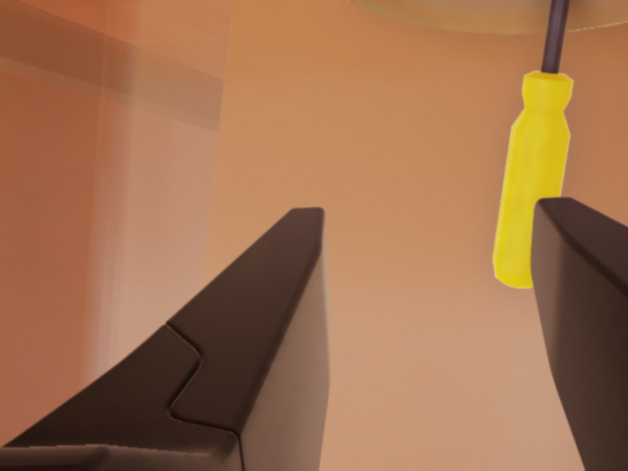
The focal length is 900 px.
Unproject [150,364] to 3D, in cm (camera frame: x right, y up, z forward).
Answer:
(-1.3, -1.0, 6.9)

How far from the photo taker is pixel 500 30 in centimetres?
17.8

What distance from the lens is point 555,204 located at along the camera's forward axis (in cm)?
10.2

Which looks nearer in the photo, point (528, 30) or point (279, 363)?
point (279, 363)

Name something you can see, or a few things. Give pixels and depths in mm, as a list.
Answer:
- yellow handled screwdriver (546, 115): 167 mm

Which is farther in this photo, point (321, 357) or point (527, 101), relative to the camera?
point (527, 101)

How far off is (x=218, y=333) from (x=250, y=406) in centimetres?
1.2

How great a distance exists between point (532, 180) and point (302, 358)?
98 mm

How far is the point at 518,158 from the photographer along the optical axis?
0.169 meters

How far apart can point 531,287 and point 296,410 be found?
0.345ft

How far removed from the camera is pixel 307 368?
0.283 ft

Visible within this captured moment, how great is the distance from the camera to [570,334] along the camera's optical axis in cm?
9.3

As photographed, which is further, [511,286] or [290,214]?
[511,286]

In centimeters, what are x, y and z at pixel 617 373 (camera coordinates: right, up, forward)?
(2.8, -1.3, 8.2)

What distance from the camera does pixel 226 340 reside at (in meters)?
0.073

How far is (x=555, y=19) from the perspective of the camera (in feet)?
0.539

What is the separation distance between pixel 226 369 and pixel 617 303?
0.036 m

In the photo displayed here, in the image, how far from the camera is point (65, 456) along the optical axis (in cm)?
3.7
